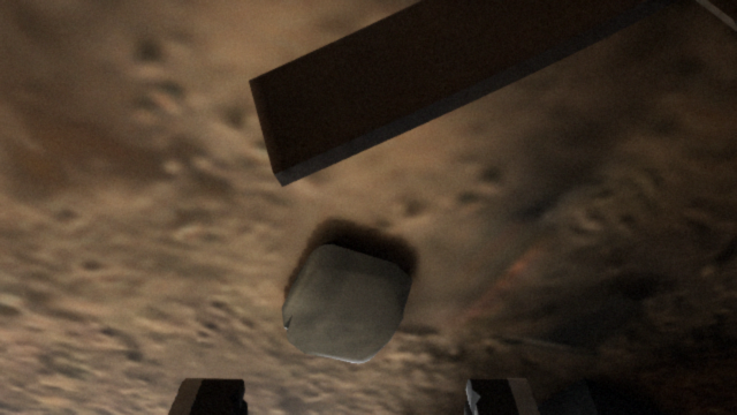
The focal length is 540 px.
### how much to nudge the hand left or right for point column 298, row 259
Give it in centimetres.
1.8 left

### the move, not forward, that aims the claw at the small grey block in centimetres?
0.4 left, 1.3 up

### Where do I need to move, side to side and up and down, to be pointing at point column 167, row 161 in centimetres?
4.9 left, 5.6 up

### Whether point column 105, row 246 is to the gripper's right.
no

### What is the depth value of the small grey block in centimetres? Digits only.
16.3

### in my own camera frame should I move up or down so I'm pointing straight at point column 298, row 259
up

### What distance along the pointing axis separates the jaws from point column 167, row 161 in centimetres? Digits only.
2.3

